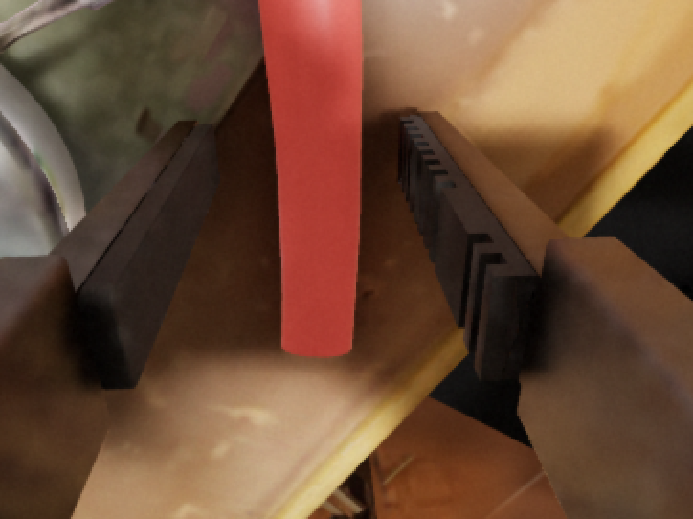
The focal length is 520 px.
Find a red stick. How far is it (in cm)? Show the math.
Position in the image: (322, 73)
Edge pixels: (271, 118), (361, 111)
Size in pixels = sqrt((361 - 271)^2 + (118 - 111)^2) = 90 px
Physical size: about 1.6 cm
Depth = focal length * physical size / size in pixels = 520 * 1.6 / 90 = 9.2 cm
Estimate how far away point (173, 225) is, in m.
0.066
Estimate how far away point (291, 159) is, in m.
0.097
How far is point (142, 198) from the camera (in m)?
0.064
